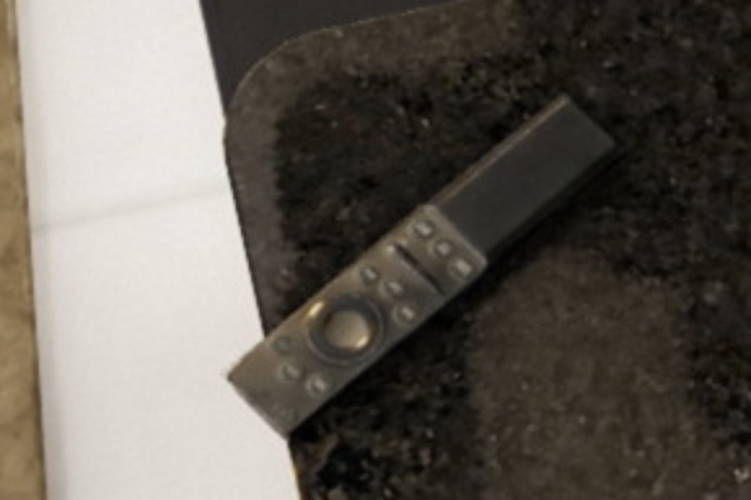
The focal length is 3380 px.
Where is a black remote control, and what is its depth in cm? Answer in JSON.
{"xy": [402, 262], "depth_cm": 118.4}
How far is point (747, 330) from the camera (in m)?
1.179
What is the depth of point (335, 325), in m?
1.172
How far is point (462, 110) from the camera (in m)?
1.233
